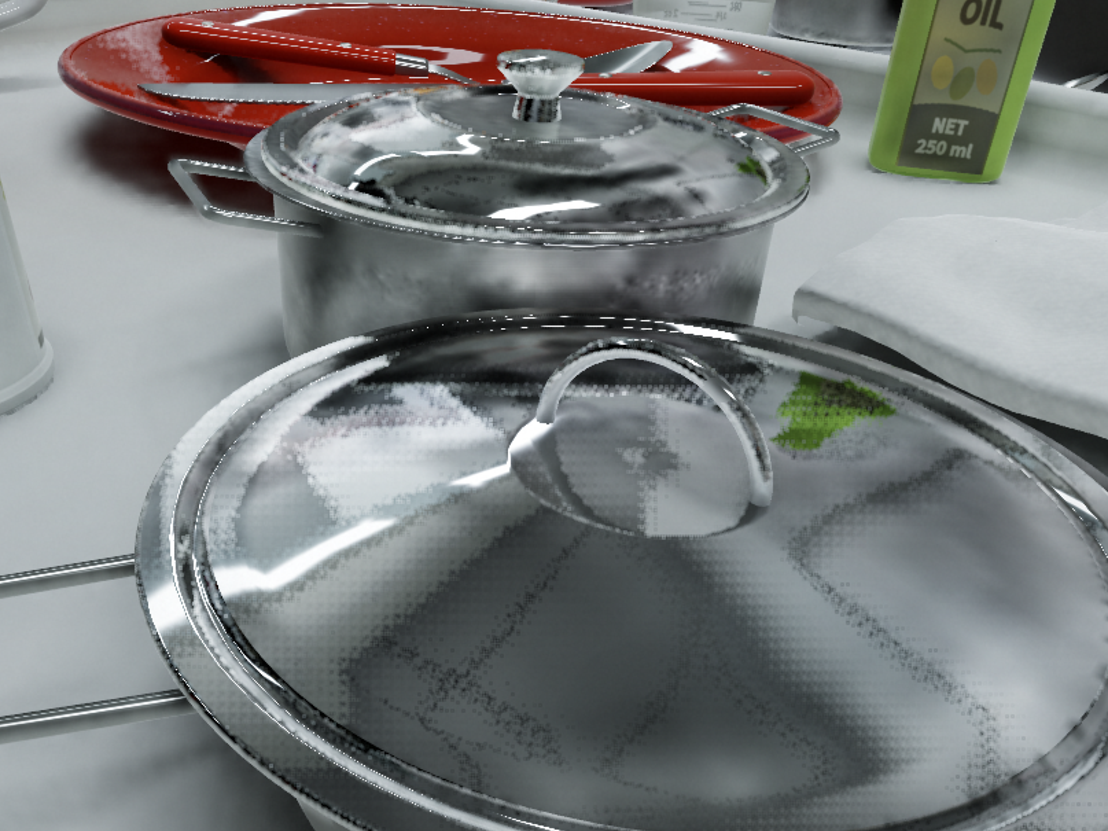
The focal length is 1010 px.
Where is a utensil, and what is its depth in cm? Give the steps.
Location: (294, 48)
Endpoints: (160, 29), (462, 75)
Span in pixels = sqrt((462 - 160)^2 + (75 - 29)^2) = 305 px
Real span ≈ 11.2 cm
Depth = focal length * real span / span in pixels = 1010 * 11.2 / 305 = 37.1 cm
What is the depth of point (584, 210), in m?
0.147
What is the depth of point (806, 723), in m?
0.074
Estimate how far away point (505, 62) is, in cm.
16.9
